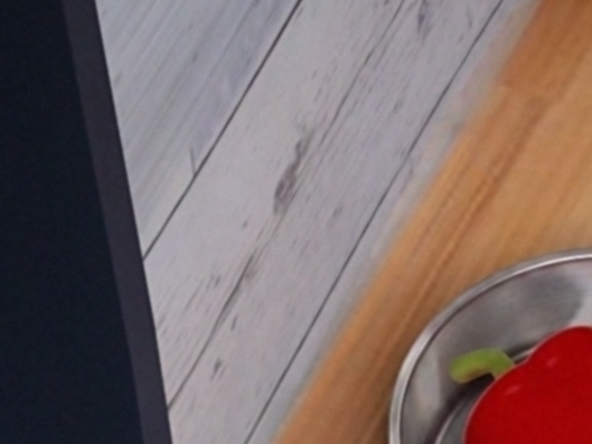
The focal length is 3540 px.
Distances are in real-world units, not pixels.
The Euclidean distance from pixel (556, 327) to pixel (517, 337) measures 1.0 cm.
The camera sees pixel (556, 327) at a depth of 83.9 cm.
The distance from the camera to pixel (571, 52) is 89.6 cm.
The real-world distance between pixel (513, 98) and pixel (403, 275) is approximately 6.0 cm.
